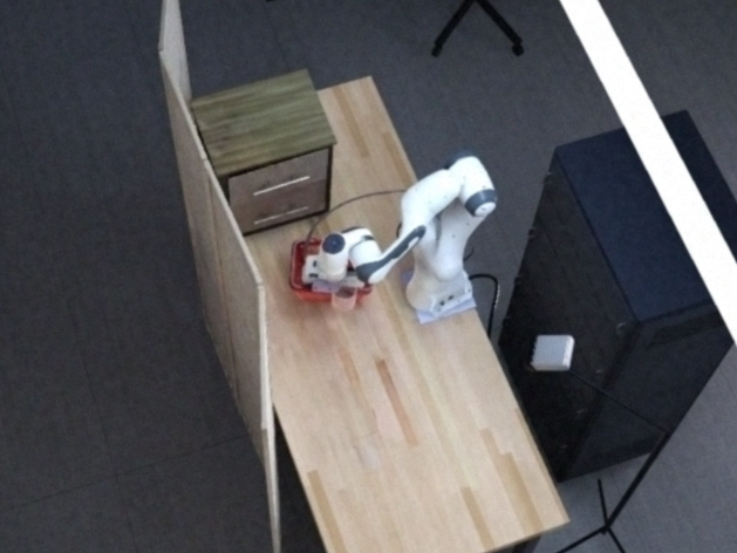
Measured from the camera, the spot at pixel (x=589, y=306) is four hundred twenty-one centimetres away.
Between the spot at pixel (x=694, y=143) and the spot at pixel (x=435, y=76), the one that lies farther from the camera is the spot at pixel (x=435, y=76).
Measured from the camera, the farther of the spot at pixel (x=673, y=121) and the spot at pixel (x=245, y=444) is the spot at pixel (x=245, y=444).
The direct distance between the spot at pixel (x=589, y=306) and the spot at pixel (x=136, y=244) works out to two hundred seventeen centimetres.
